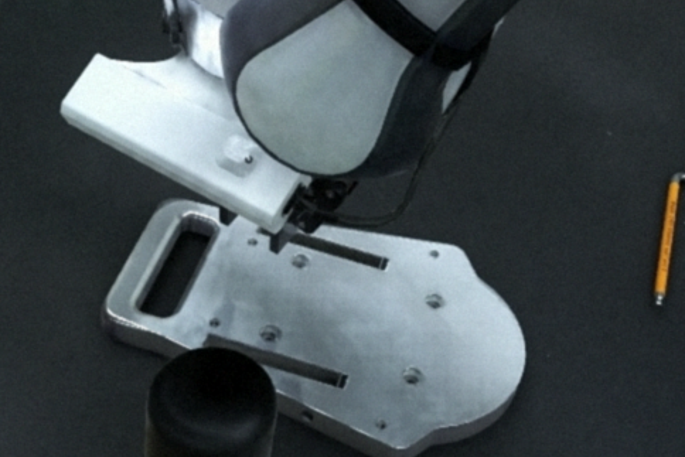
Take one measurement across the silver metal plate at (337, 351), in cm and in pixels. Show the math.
True span ~ 28.4 cm
Edges: (145, 229), (513, 397)
Apparent span = sqrt((513 - 145)**2 + (397 - 229)**2) = 405 px
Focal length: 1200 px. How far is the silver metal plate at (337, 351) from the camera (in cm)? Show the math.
Distance = focal length * true span / apparent span = 1200 * 28.4 / 405 = 84.1 cm
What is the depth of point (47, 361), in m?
0.79
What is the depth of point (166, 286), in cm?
84.7
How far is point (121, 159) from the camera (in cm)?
92.8
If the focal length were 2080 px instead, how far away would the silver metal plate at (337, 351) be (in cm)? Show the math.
Distance = focal length * true span / apparent span = 2080 * 28.4 / 405 = 145.9 cm
